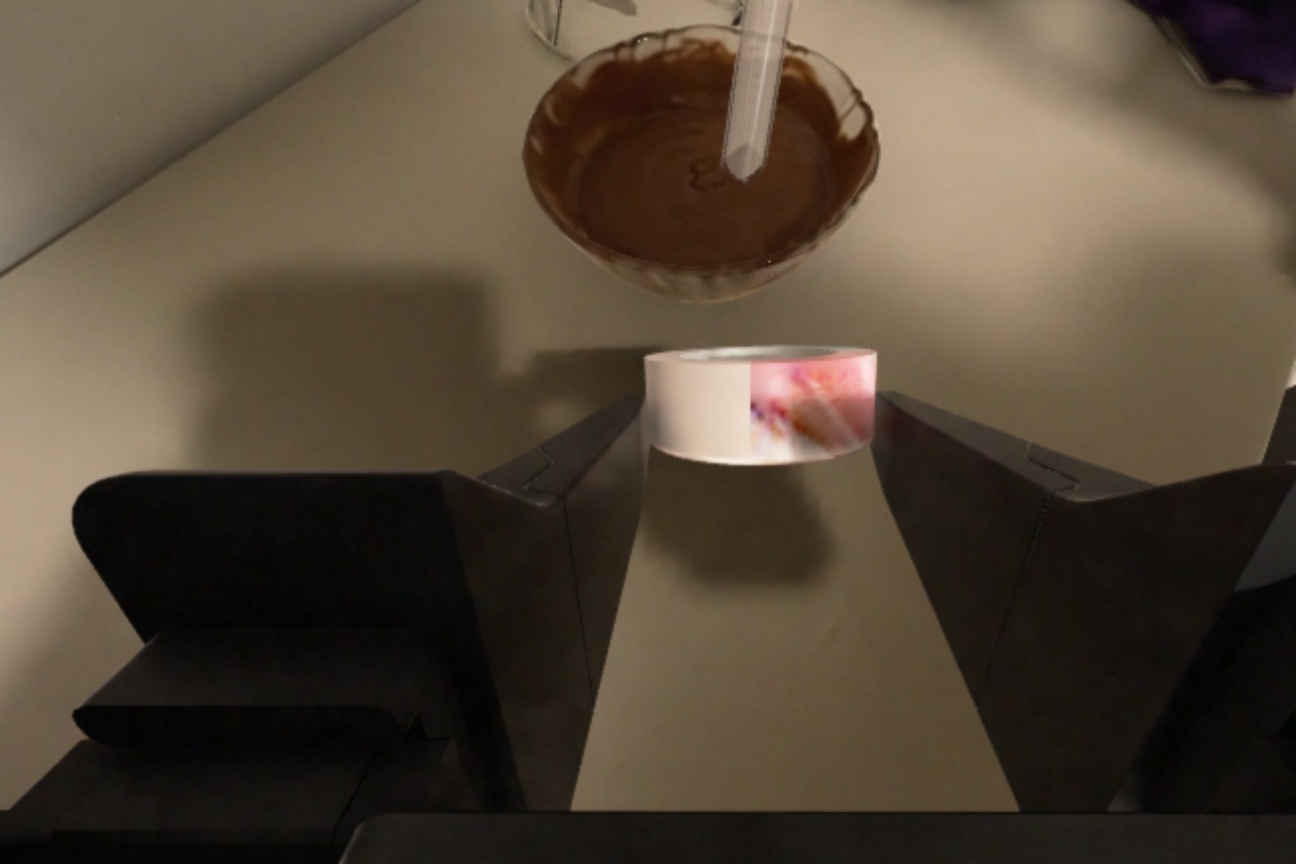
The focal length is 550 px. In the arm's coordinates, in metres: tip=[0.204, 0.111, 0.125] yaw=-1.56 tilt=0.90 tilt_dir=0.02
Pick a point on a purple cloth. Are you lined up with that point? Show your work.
Purple cloth: pixel (1284, 1)
Going straight down, the gripper lands at: (737, 514)
Error right in the picture ≈ 0.262 m
Error up in the picture ≈ 0.235 m
Picture right, in the arm's axes = (cos(yaw), sin(yaw)) = (cos(-1.56), sin(-1.56)) = (0.011, -1.000)
Picture up, in the arm's axes = (-sin(yaw), cos(yaw)) = (1.000, 0.011)
Move = error right × picture right + error up × picture up = 0.262 × (0.011, -1.000) + 0.235 × (1.000, 0.011) = (0.238, -0.259) m
New position = tip + move = (0.204, 0.111) + (0.238, -0.259) = (0.442, -0.148) m
Length of the move = √(0.238² + (-0.259)²) = 0.352 m
Lined up (within 0.02 m)? 0.352 ≥ 0.02, so no
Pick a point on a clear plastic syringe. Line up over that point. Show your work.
Clear plastic syringe: pixel (757, 77)
Going straight down, the gripper lands at: (737, 514)
Error right in the picture ≈ 0.010 m
Error up in the picture ≈ 0.144 m
Picture right, in the arm's axes = (cos(yaw), sin(yaw)) = (cos(-1.56), sin(-1.56)) = (0.011, -1.000)
Picture up, in the arm's axes = (-sin(yaw), cos(yaw)) = (1.000, 0.011)
Move = error right × picture right + error up × picture up = 0.010 × (0.011, -1.000) + 0.144 × (1.000, 0.011) = (0.144, -0.008) m
New position = tip + move = (0.204, 0.111) + (0.144, -0.008) = (0.348, 0.103) m
Length of the move = √(0.144² + (-0.008)²) = 0.144 m
Lined up before moving (within 0.02 m)? 0.144 ≥ 0.02, so no
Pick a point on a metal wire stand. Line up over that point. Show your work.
Metal wire stand: pixel (572, 57)
Going straight down, the gripper lands at: (737, 514)
Error right in the picture ≈ -0.077 m
Error up in the picture ≈ 0.241 m
Picture right, in the arm's axes = (cos(yaw), sin(yaw)) = (cos(-1.56), sin(-1.56)) = (0.011, -1.000)
Picture up, in the arm's axes = (-sin(yaw), cos(yaw)) = (1.000, 0.011)
Move = error right × picture right + error up × picture up = -0.077 × (0.011, -1.000) + 0.241 × (1.000, 0.011) = (0.240, 0.080) m
New position = tip + move = (0.204, 0.111) + (0.240, 0.080) = (0.444, 0.191) m
Length of the move = √(0.240² + 0.080²) = 0.253 m
Lined up before moving (within 0.02 m)? 0.253 ≥ 0.02, so no
